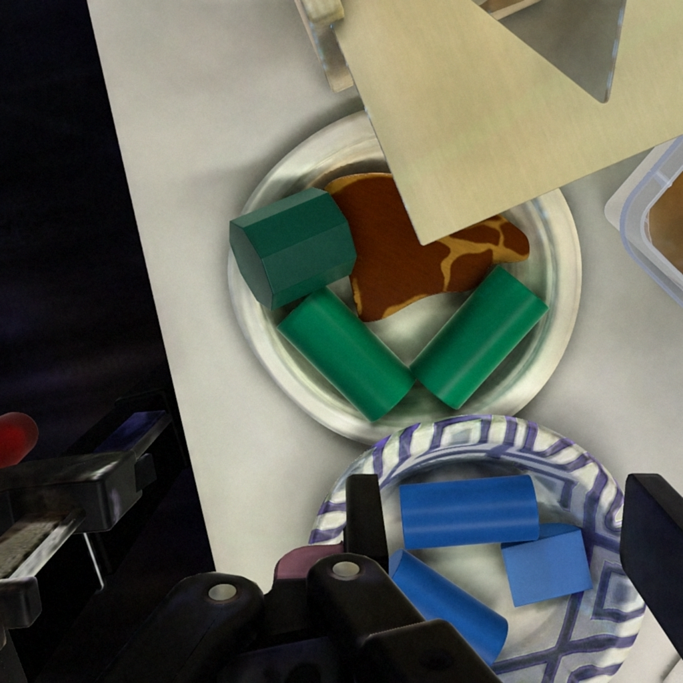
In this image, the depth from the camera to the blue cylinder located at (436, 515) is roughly 13.6in.
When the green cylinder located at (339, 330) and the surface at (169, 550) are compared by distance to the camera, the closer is the green cylinder located at (339, 330).
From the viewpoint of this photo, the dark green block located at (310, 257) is 12.3in away.
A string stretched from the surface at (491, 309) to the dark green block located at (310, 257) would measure 3.2in.
